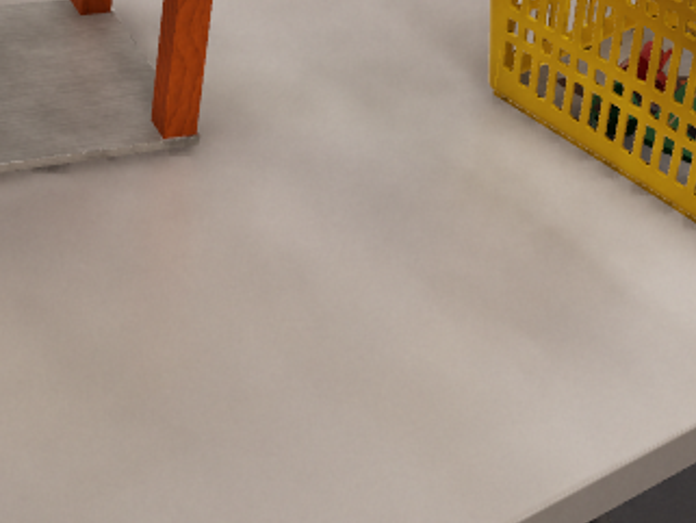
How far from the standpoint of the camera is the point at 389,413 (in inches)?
29.01

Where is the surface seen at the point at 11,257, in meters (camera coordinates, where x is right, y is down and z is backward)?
(-0.154, -0.002, -0.782)

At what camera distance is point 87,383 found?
0.72 meters

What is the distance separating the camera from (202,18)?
83.0 centimetres

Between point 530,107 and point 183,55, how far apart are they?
0.687 feet

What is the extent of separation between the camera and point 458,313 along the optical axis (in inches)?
31.48

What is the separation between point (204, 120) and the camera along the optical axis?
2.947 ft

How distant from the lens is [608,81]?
887 mm

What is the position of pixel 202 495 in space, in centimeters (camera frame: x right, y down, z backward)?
(-5.8, 9.3, -68.1)

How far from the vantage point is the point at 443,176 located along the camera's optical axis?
2.919 ft

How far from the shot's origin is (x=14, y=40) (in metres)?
0.92

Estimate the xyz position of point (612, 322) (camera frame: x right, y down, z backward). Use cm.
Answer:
(12.4, 2.8, -81.2)

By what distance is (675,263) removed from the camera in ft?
2.82
